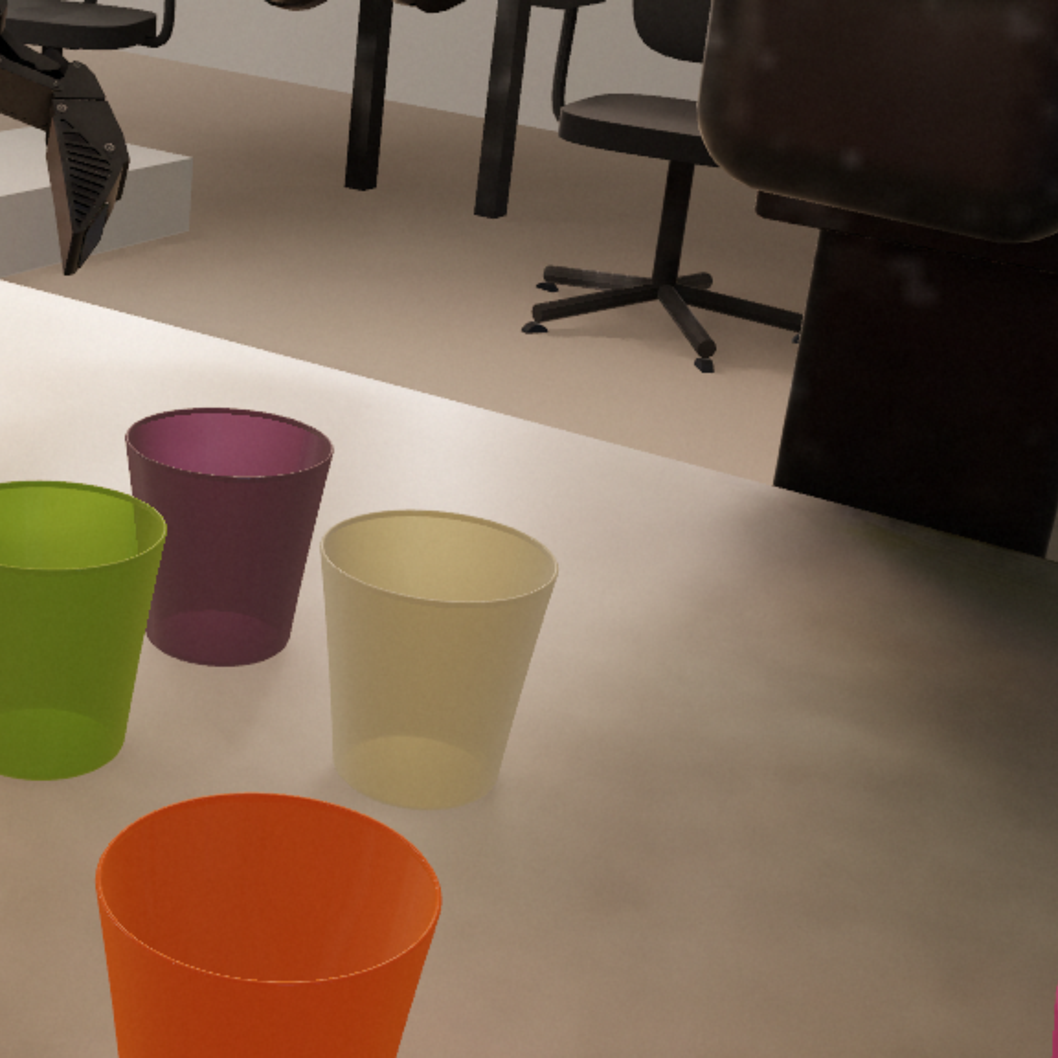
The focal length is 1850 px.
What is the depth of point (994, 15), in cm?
73.4
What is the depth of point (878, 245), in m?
0.967
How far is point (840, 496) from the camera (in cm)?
101.6
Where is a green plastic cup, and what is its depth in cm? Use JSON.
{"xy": [37, 627], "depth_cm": 59.3}
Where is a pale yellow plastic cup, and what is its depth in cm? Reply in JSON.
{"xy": [430, 619], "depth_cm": 58.6}
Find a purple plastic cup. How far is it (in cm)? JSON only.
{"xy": [210, 577], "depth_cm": 69.4}
